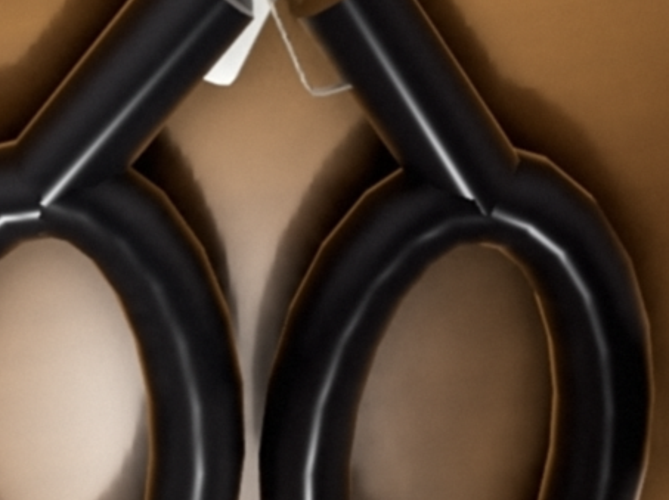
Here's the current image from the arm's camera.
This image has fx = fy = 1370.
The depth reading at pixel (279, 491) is 11.2 centimeters.
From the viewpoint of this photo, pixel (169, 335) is 10.5 centimeters away.
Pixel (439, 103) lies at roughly 10.2 centimeters from the camera.
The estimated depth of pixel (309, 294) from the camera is 10.9 centimeters.
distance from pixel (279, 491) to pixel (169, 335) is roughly 1.7 centimeters
